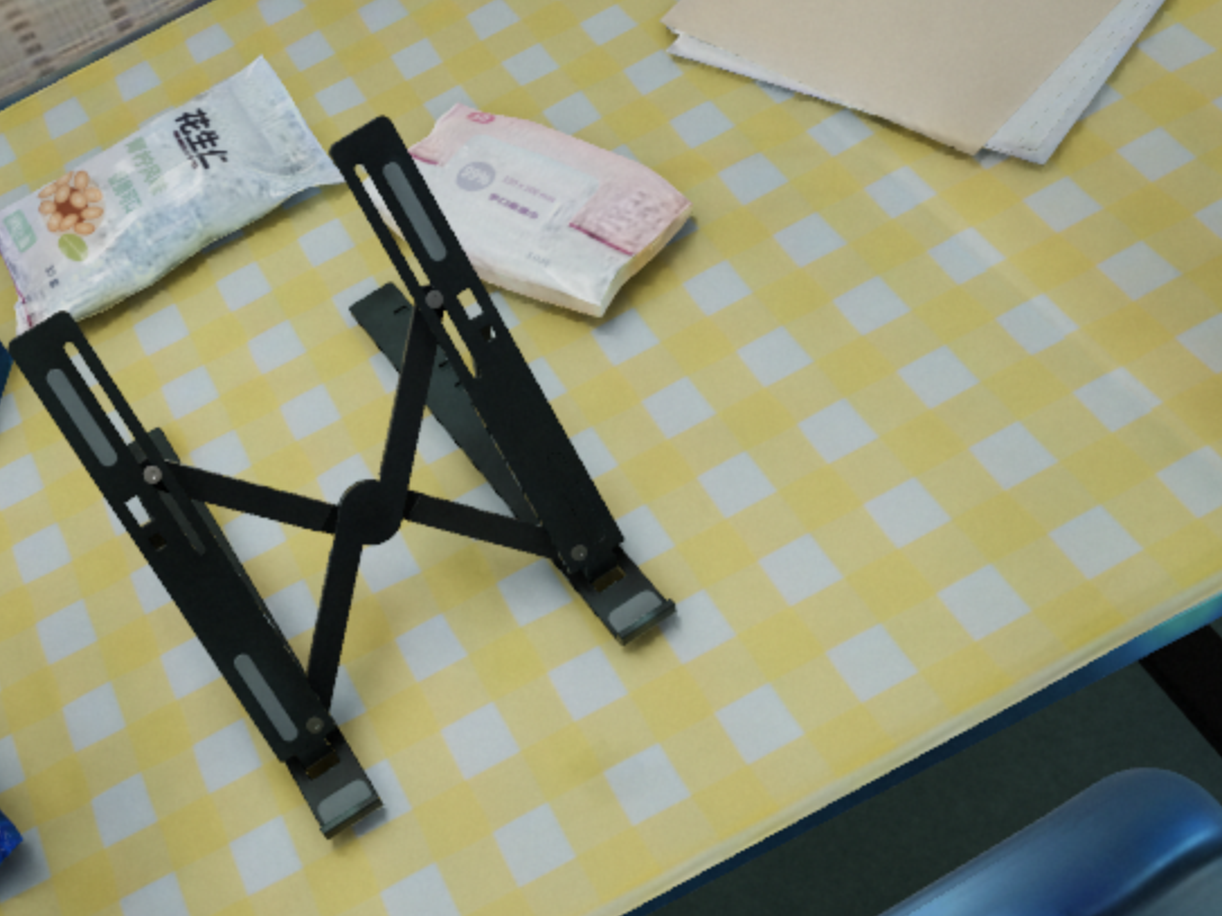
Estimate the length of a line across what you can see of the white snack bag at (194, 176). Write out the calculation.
Real span ≈ 19.6 cm
Endpoints: (11, 275), (303, 118)
Apparent span = √((303 − 11)² + (275 − 118)²) = 332 px
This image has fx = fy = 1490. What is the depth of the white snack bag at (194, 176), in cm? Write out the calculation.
Depth = focal length × real span / apparent span = 1490 × 19.6 / 332 = 88.0 cm
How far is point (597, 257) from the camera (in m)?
0.760
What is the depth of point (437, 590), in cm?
70.8
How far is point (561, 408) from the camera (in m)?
0.747
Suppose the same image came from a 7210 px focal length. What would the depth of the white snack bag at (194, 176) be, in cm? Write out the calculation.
Depth = focal length × real span / apparent span = 7210 × 19.6 / 332 = 425.7 cm
